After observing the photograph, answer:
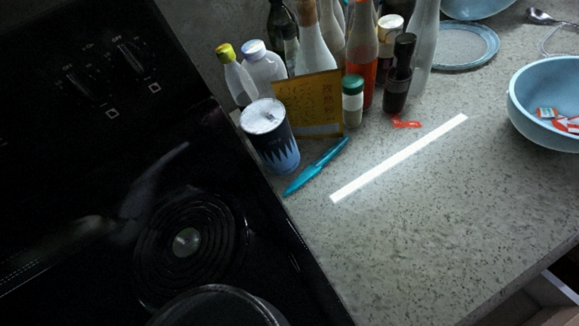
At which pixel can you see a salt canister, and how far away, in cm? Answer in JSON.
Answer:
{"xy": [276, 145], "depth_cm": 40.6}

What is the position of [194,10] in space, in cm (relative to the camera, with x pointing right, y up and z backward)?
(-17.9, 28.8, -44.2)

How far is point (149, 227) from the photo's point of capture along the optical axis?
1.401 ft

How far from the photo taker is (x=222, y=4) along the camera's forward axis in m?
0.456

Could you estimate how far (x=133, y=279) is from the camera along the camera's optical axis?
387 millimetres

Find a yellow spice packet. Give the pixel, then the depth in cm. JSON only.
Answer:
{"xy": [314, 96], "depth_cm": 41.8}

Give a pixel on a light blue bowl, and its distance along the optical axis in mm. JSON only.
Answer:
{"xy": [562, 75], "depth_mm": 406}

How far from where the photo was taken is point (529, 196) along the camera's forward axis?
1.194ft

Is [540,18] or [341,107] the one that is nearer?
[341,107]

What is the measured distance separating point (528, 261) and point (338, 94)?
36.6 cm

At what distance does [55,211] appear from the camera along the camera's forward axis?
43.4cm

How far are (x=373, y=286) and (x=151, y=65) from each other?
1.547 feet

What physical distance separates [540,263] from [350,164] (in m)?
0.298

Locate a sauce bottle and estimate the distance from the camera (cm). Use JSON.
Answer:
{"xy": [360, 63], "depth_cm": 42.3}

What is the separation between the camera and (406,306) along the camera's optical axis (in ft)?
1.071

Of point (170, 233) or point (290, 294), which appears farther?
point (170, 233)

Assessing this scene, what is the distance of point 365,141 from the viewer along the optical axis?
0.487 metres

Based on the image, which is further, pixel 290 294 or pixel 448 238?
pixel 448 238

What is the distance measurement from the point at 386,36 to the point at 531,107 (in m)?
0.297

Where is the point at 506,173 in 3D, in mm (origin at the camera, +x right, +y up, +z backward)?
(362, -18, -390)

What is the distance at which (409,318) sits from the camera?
0.318m
